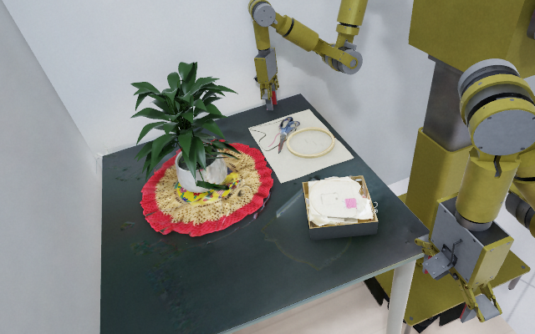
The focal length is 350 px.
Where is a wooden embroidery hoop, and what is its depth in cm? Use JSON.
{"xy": [292, 152], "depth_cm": 110.3}
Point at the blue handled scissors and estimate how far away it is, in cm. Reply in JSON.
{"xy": [283, 134], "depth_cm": 118.4}
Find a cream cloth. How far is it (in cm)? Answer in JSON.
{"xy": [283, 164], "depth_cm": 107.7}
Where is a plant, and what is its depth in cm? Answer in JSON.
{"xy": [189, 98], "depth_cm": 77.9}
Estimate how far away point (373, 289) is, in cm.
139.2
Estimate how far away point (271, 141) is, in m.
1.18
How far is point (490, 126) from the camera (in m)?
0.35
